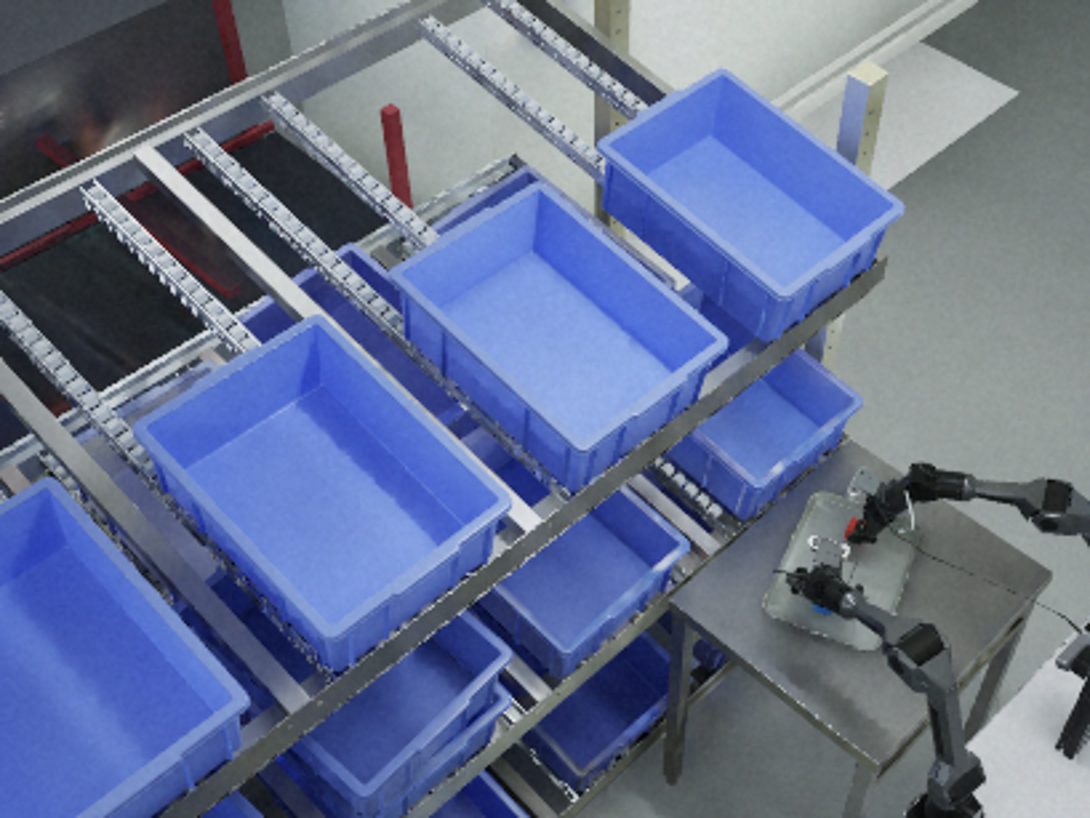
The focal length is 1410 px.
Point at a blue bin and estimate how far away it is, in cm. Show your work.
Location: (582, 318)
Edges: (450, 230), (660, 426)
Size in the image = sqrt((660 - 450)^2 + (426 - 230)^2) = 287 px
Real size ≈ 50.5 cm
Distance = focal length * real size / size in the image = 1410 * 50.5 / 287 = 248.1 cm
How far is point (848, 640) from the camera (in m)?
2.838
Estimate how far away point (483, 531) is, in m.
2.206
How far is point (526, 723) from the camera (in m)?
2.747
